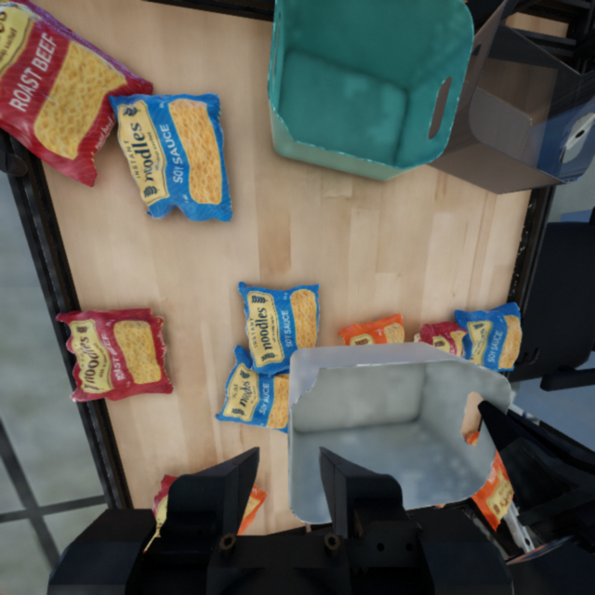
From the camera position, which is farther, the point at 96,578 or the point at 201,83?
the point at 201,83

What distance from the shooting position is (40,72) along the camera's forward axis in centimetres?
17.5

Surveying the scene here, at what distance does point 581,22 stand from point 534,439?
0.561 meters

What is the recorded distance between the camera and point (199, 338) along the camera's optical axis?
0.296 metres

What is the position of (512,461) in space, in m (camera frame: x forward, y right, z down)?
(0.157, 0.175, 0.133)

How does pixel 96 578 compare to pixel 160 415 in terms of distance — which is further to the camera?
pixel 160 415

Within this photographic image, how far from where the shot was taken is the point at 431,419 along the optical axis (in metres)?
0.247

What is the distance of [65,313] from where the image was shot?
24.3cm

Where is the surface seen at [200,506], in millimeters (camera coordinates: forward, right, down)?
(99, -50, 107)

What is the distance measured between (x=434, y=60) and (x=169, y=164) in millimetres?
331

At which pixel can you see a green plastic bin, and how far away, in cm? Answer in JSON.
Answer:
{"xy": [331, 77], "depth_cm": 25.0}

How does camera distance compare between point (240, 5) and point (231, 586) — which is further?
point (240, 5)

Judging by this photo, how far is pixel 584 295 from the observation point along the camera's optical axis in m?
0.658

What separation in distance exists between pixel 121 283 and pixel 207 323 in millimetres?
123

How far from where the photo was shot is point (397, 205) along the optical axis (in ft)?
0.991

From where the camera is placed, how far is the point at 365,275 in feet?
1.043

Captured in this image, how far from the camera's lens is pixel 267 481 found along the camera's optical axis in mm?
373
